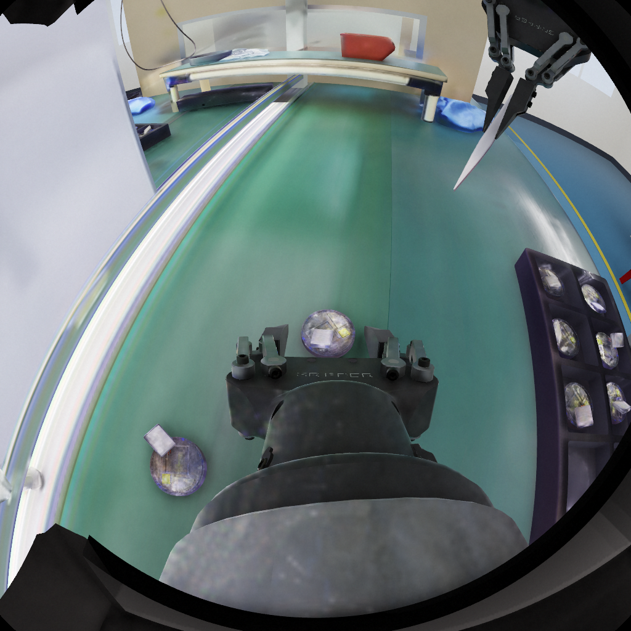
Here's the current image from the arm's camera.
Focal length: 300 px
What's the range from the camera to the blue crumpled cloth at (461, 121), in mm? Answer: 514 millimetres
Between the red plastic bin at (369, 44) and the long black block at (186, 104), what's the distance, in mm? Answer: 469 millimetres
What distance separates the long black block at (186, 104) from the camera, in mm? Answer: 586 millimetres
